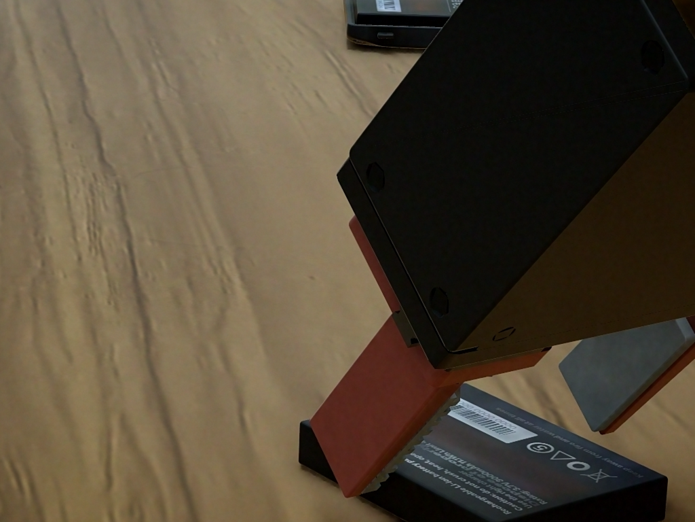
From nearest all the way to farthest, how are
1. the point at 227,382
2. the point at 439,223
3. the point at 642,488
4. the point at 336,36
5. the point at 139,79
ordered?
the point at 439,223
the point at 642,488
the point at 227,382
the point at 139,79
the point at 336,36

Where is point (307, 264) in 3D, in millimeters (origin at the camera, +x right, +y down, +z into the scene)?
(-11, 1, 729)

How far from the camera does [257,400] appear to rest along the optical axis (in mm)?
624

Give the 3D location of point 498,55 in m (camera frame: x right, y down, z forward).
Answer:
(0.025, -0.034, 0.434)

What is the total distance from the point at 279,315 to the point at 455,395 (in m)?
0.173

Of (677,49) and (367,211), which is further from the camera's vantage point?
(367,211)

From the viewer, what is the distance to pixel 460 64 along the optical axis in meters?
0.442

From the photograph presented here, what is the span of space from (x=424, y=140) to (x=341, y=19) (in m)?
0.591

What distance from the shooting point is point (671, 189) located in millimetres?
433

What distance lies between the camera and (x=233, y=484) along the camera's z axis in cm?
57.4

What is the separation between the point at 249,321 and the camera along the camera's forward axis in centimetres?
68.0

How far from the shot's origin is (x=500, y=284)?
44.2 cm

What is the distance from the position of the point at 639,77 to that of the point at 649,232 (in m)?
0.046

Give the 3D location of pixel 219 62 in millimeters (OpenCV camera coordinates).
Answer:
(-47, -73, 959)

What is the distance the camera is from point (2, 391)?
624 millimetres

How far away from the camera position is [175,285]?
0.706 metres

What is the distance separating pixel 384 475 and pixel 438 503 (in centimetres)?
1.4

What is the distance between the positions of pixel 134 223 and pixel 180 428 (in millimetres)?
164

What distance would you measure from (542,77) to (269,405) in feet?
0.697

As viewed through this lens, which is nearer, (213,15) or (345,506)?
(345,506)

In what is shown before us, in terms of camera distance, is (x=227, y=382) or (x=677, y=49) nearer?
(x=677, y=49)

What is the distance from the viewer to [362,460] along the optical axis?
1.762 feet

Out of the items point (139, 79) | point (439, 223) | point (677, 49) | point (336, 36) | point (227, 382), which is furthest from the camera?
point (336, 36)
